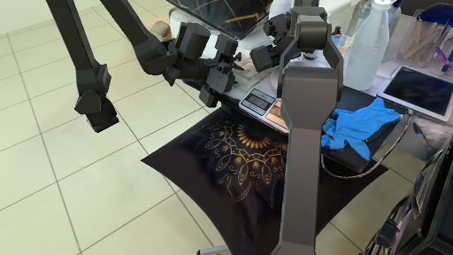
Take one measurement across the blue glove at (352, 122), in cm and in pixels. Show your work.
Real size ≈ 9.5 cm
Endpoints: (338, 112), (373, 138)
Apparent size = √((373 - 338)² + (138 - 112)²) = 44 px
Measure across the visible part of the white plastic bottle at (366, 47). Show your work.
Real size ≈ 8.1 cm
Endpoints: (352, 42), (383, 54)
Apparent size = √((383 - 352)² + (54 - 42)²) = 33 px
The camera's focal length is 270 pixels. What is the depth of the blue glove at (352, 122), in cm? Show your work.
Distance from the camera = focal length × real size / apparent size = 270 × 9.5 / 44 = 58.3 cm
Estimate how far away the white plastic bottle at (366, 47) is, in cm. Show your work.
Distance from the camera = focal length × real size / apparent size = 270 × 8.1 / 33 = 66.3 cm
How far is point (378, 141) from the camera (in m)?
0.581
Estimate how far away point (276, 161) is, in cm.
64.2
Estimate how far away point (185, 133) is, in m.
0.799
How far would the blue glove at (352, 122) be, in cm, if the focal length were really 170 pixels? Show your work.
Distance from the camera = focal length × real size / apparent size = 170 × 9.5 / 44 = 36.7 cm
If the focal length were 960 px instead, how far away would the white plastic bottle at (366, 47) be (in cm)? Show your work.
Distance from the camera = focal length × real size / apparent size = 960 × 8.1 / 33 = 235.6 cm
